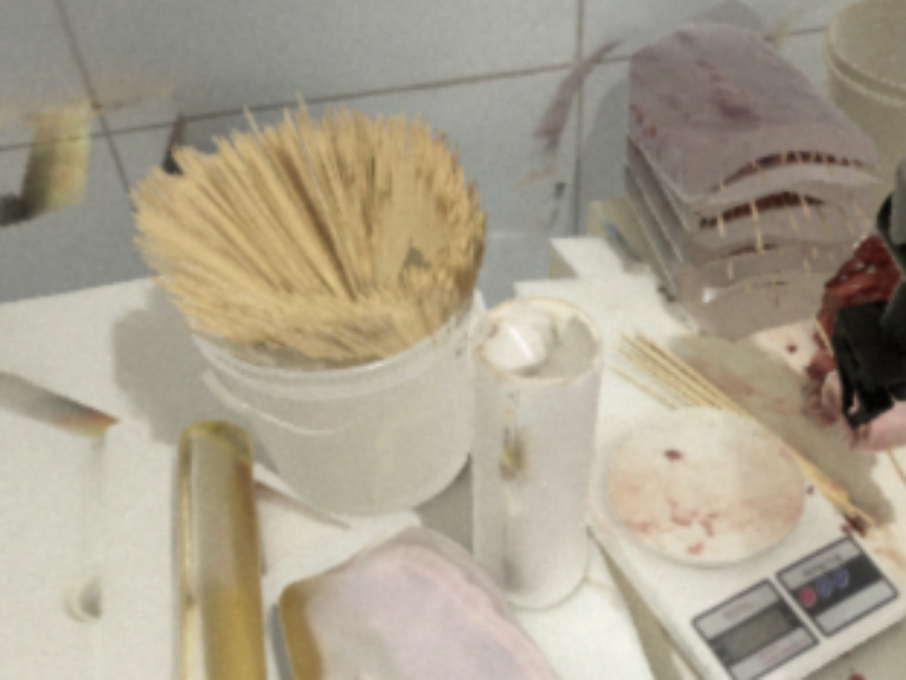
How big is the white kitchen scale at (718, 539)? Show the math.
Real size ≈ 22.5 cm
Opposite edges: (637, 424), (827, 661)
Size in the image = √((827 - 637)² + (661 - 424)²) = 304 px
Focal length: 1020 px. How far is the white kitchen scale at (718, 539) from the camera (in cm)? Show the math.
Distance from the camera = focal length × real size / size in the image = 1020 × 22.5 / 304 = 75.5 cm
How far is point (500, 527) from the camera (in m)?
0.65
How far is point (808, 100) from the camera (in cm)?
87.2
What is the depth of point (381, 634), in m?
0.63
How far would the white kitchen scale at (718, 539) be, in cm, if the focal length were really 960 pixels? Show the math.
Distance from the camera = focal length × real size / size in the image = 960 × 22.5 / 304 = 71.1 cm
